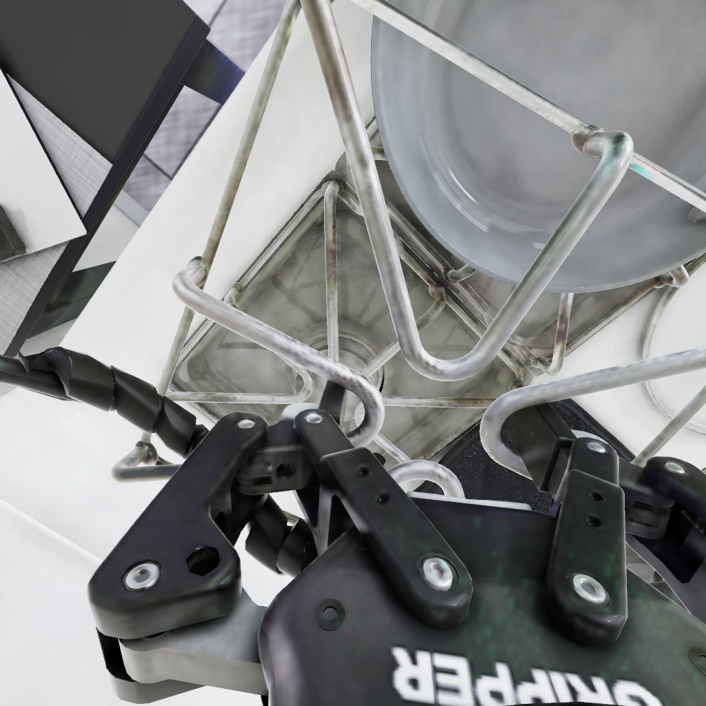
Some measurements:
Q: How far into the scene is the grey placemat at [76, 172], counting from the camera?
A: approx. 427 millimetres
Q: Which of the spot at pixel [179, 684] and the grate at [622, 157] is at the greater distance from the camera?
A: the grate at [622, 157]
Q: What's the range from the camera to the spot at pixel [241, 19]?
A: approx. 971 millimetres
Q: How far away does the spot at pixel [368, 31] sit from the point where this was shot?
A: approx. 231 millimetres
